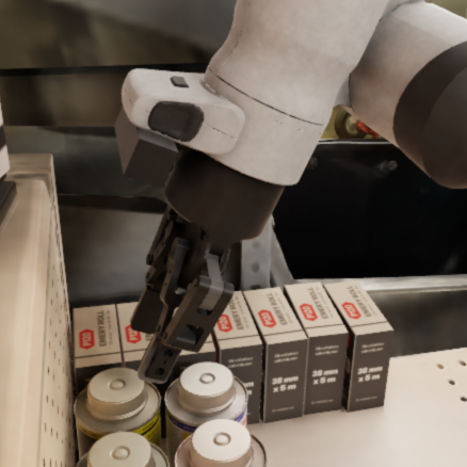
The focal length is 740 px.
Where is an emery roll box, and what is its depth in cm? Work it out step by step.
Pixel: (321, 365)
Edges: (310, 282), (331, 410)
Size in the image = √((331 − 310)² + (410 − 282)²) = 130 px
Physical size ≈ 12.2 cm
Depth = focal length × physical size / size in the image = 740 × 12.2 / 130 = 69.4 cm
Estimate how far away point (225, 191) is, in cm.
47.4
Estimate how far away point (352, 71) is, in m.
0.498
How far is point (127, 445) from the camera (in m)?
0.506
